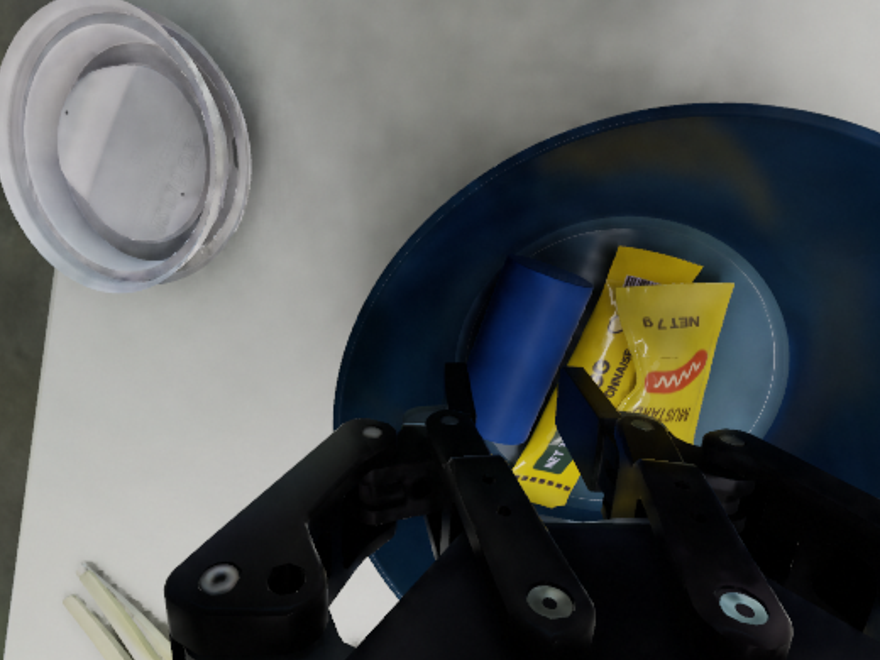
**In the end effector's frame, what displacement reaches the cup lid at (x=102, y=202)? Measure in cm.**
You'd move 14.8 centimetres to the left, 5.8 centimetres up and 4.0 centimetres forward.

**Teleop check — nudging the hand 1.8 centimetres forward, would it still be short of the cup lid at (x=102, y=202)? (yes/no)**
Yes

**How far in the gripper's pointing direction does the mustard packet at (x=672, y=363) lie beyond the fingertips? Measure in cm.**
Looks like 1.0 centimetres.

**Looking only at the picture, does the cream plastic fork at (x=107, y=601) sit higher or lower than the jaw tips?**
The cream plastic fork at (x=107, y=601) is lower in the picture.

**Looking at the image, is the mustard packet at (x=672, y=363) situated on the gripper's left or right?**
Hmm, right.

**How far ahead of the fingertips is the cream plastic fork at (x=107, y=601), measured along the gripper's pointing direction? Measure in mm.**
About 51 millimetres, forward only.

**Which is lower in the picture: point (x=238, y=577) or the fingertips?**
Point (x=238, y=577) is lower in the picture.

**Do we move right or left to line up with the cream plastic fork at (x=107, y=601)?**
The answer is left.

